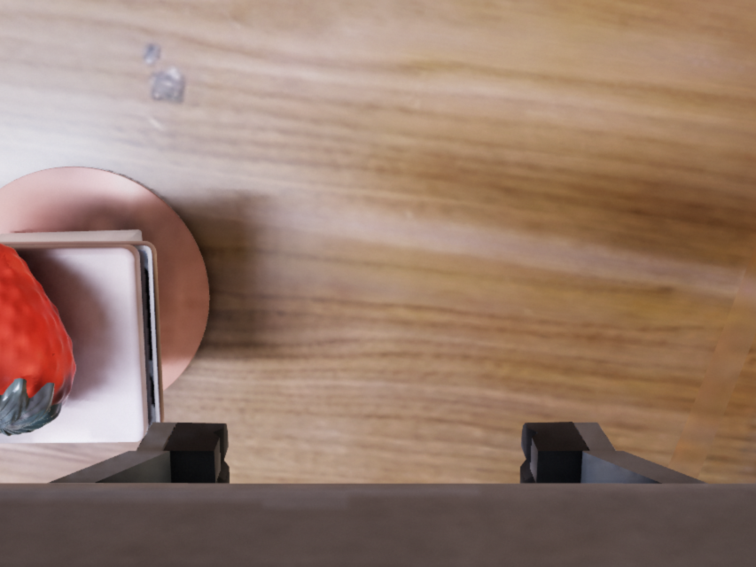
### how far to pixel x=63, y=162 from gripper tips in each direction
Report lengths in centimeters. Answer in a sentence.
Move 11.5 centimetres to the left, 4.0 centimetres up and 18.0 centimetres forward.

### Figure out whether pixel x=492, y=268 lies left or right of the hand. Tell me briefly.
right

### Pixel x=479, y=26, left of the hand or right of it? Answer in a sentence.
The answer is right.

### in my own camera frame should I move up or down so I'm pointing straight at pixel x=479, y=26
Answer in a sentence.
Go up.

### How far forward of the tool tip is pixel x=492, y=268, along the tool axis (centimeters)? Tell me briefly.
Roughly 18.4 centimetres.

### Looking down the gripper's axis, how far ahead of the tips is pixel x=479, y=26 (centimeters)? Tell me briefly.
About 18.5 centimetres along the axis.

